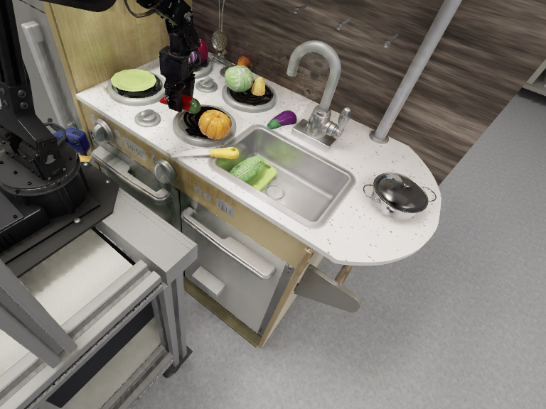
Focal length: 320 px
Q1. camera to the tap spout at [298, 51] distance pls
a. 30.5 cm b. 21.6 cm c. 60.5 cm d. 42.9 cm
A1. c.

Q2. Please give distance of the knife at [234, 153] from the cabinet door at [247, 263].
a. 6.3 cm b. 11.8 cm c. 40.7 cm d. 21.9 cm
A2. d.

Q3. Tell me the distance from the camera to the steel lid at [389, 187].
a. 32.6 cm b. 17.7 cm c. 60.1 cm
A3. c.

